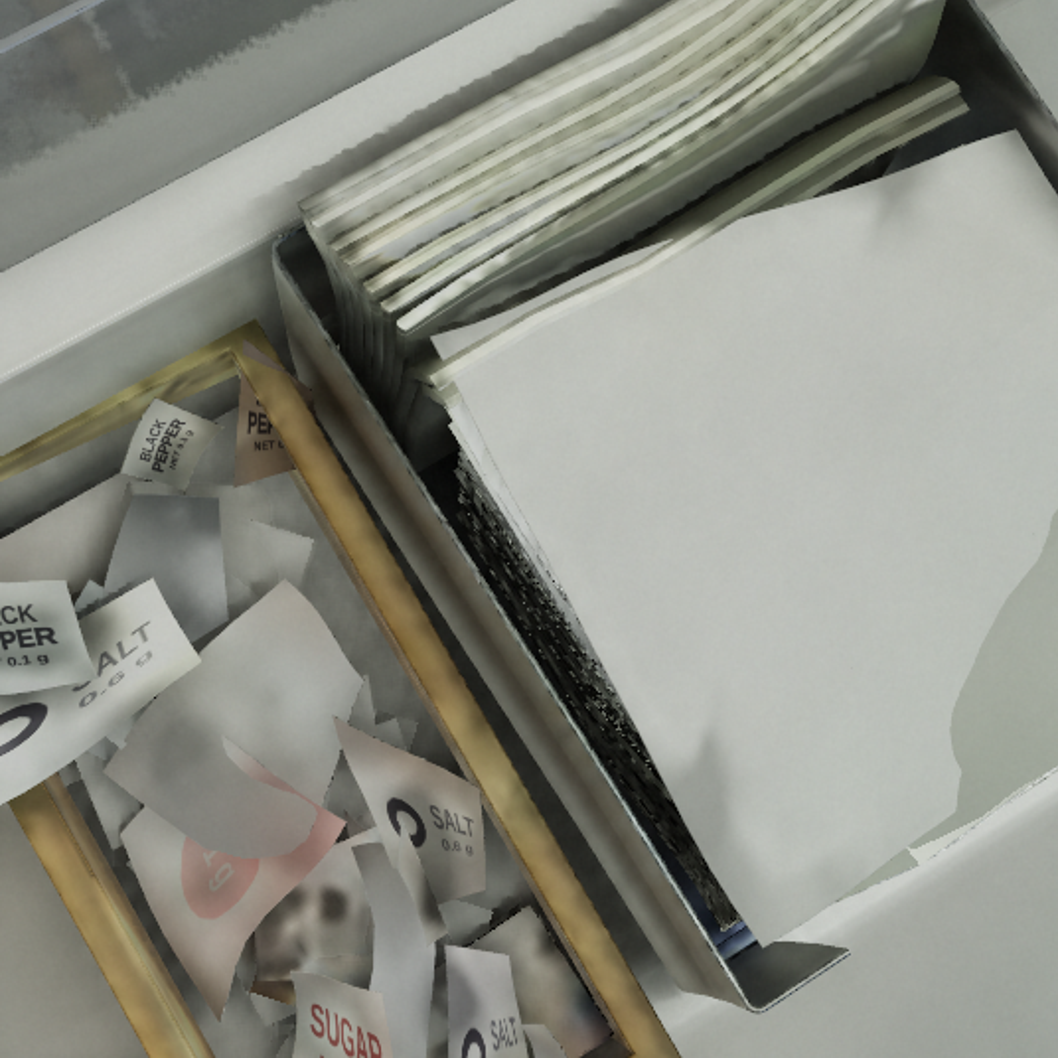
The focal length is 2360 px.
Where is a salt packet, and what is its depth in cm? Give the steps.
Position in the image: (411, 778)
Edge pixels: (373, 817), (463, 778)
Apparent size = sqrt((463 - 373)**2 + (817 - 778)**2) = 98 px
Physical size ~ 2.0 cm
Depth = focal length * physical size / apparent size = 2360 * 2.0 / 98 = 48.2 cm
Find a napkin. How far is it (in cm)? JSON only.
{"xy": [794, 691], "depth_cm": 43.5}
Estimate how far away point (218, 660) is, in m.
0.47
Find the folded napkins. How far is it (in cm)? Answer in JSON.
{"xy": [618, 164], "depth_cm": 43.3}
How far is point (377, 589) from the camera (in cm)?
47.2
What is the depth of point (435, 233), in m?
0.43
